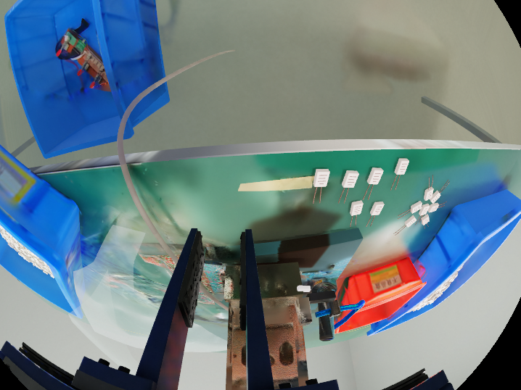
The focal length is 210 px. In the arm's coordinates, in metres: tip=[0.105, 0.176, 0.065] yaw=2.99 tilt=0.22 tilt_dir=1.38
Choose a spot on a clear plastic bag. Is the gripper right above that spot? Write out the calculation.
Clear plastic bag: at (124, 317)
Spot straight below the gripper: (227, 190)
Offset right in the image ≈ -0.143 m
Offset up in the image ≈ -0.163 m
Image right, in the arm's axes = (cos(yaw), sin(yaw)) = (cos(2.99), sin(2.99)) = (-0.989, 0.151)
Image up, in the arm's axes = (-sin(yaw), cos(yaw)) = (-0.151, -0.989)
Move = offset right · image right + offset up · image up = -0.143 · (-0.989, 0.151) + (-0.163) · (-0.151, -0.989) = (0.166, 0.140) m
Goal = tip + move = (0.105, 0.176) + (0.166, 0.140) = (0.271, 0.316) m
Distance to move = √(0.166² + 0.140²) = 0.217 m
Lined up (within 0.02 m)? 0.217 ≥ 0.02, so no
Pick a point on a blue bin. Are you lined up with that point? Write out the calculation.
Blue bin: at (464, 242)
Spot straight below the gripper: (227, 190)
Offset right in the image ≈ 0.305 m
Offset up in the image ≈ -0.058 m
Image right, in the arm's axes = (cos(yaw), sin(yaw)) = (cos(2.99), sin(2.99)) = (-0.989, 0.151)
Image up, in the arm's axes = (-sin(yaw), cos(yaw)) = (-0.151, -0.989)
Move = offset right · image right + offset up · image up = 0.305 · (-0.989, 0.151) + (-0.058) · (-0.151, -0.989) = (-0.293, 0.103) m
Goal = tip + move = (0.105, 0.176) + (-0.293, 0.103) = (-0.188, 0.279) m
Distance to move = √((-0.293)² + 0.103²) = 0.311 m
Lined up (within 0.02 m)? 0.311 ≥ 0.02, so no
